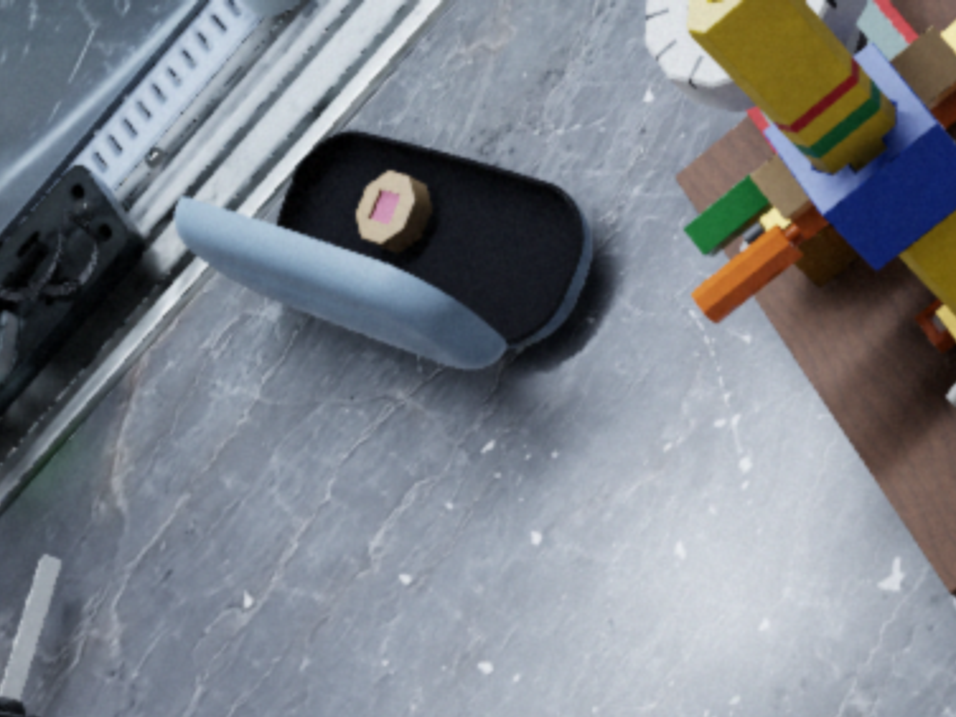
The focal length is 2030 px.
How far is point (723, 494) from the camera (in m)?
0.699
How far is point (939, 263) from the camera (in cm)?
55.9
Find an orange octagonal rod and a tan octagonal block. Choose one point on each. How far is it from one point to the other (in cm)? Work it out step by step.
Orange octagonal rod: at (715, 298), depth: about 62.9 cm
Tan octagonal block: at (390, 197), depth: about 83.0 cm
Offset across the image: about 11.9 cm
Depth offset = 83.0 - 62.9 = 20.1 cm
Total distance = sqrt(offset across the image^2 + depth offset^2) = sqrt(11.9^2 + 20.1^2) = 23.4 cm
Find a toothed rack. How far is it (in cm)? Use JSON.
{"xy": [47, 563], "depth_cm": 87.2}
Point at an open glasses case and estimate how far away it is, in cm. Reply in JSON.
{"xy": [486, 232], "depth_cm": 80.5}
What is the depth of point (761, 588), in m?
0.677
